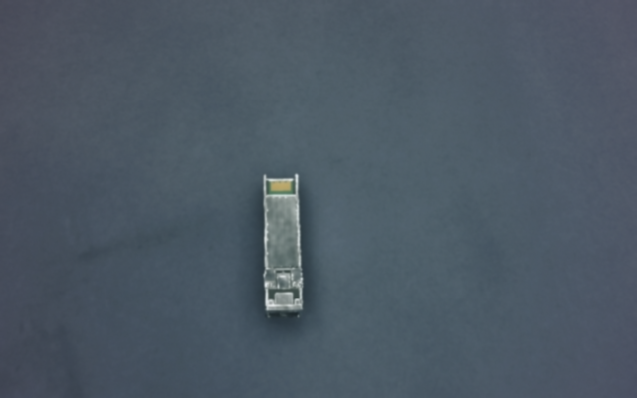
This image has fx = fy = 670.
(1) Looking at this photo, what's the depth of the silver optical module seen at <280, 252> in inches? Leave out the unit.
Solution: 10.0
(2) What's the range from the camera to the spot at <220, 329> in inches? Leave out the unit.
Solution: 9.7
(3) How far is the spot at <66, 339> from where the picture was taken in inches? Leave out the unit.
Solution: 9.5
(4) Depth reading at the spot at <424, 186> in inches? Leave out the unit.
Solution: 11.0
